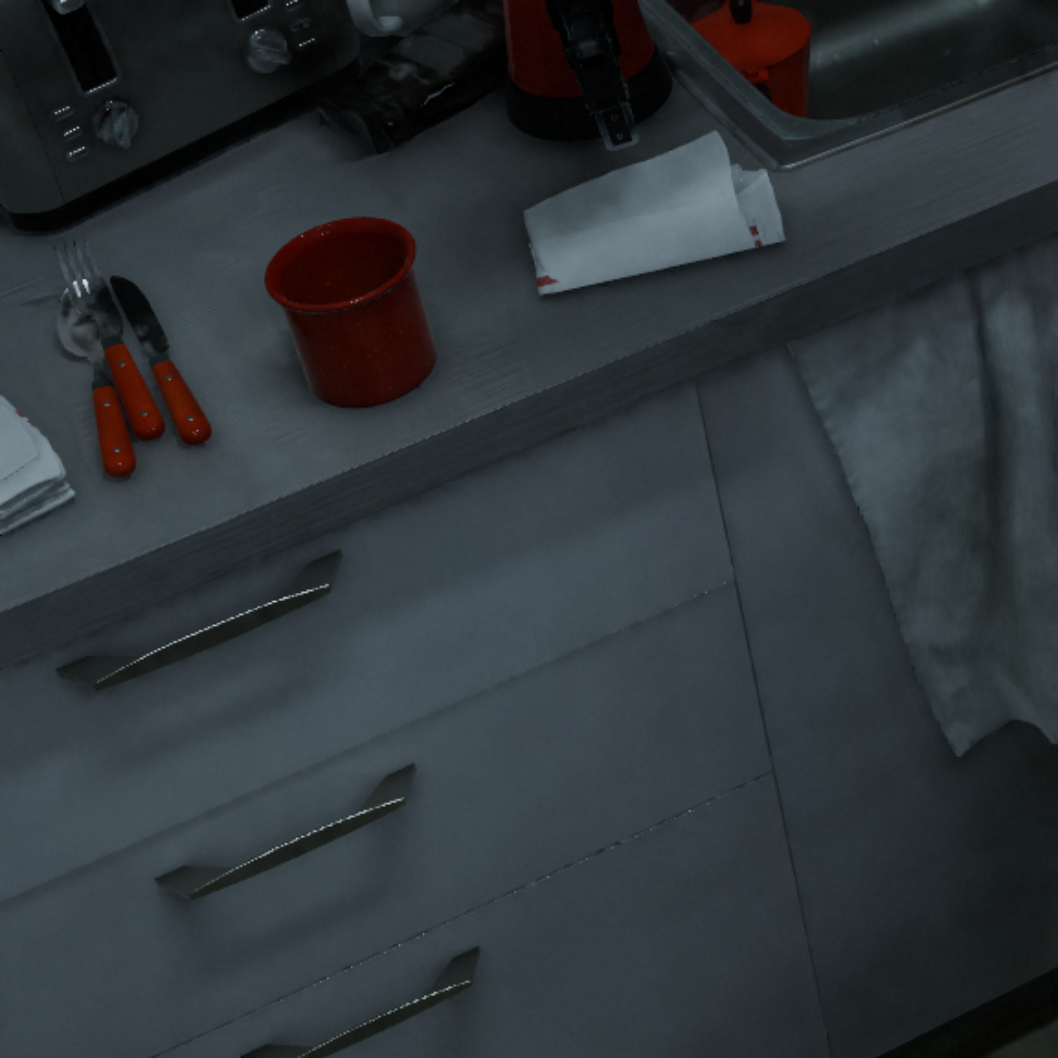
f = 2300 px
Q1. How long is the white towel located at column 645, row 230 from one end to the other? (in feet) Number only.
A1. 0.5

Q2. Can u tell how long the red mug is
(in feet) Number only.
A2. 0.4

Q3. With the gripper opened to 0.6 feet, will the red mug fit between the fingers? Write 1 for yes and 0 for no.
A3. 1

